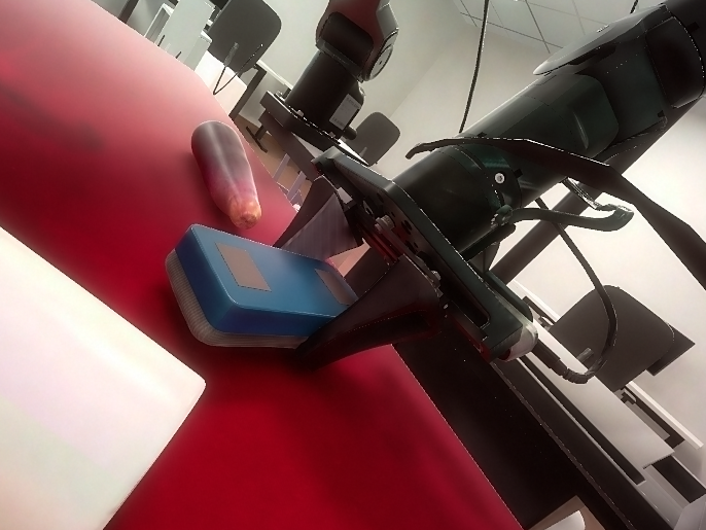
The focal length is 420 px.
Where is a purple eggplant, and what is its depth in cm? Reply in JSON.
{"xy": [226, 159], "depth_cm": 32.1}
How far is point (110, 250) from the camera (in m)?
0.19
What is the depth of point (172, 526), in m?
0.12
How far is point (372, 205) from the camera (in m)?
0.25
